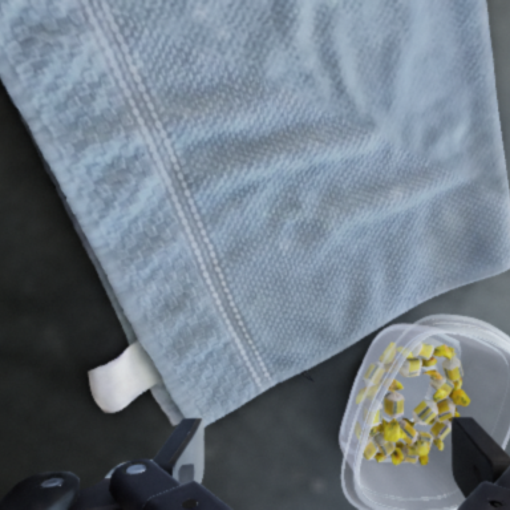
[request] How far does the hand have to reach forward to get level with the sweet at pixel (409, 432)? Roughly is fine.
[reply] 25 centimeters
[request] Compute the x-y correction (end-effector frame, no approach) needed to point the gripper at point (12, 98). Roughly is fine.
[reply] 16 centimeters left / 15 centimeters up
[request] Where's point (83, 226) relative to you, gripper frame, all three ways? Roughly is fine.
[reply] 14 centimeters left / 8 centimeters up / 9 centimeters forward
